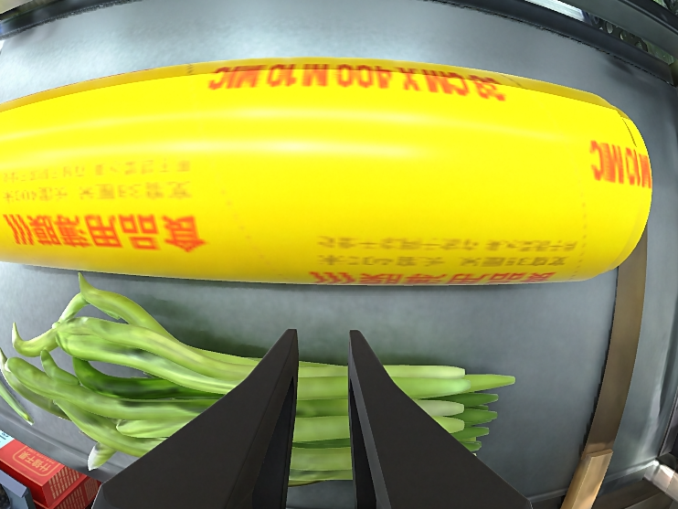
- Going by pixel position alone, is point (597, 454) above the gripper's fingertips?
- no
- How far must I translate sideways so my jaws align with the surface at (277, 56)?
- left 31 millimeters
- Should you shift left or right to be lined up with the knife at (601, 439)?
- right
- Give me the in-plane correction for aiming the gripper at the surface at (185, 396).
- left 60 millimeters, then down 43 millimeters
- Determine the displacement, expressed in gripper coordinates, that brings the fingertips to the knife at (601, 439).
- right 196 millimeters, then down 130 millimeters, then forward 7 millimeters
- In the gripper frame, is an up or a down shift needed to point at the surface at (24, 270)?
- down
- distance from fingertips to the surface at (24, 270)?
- 231 millimeters
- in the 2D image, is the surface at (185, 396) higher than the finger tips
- no
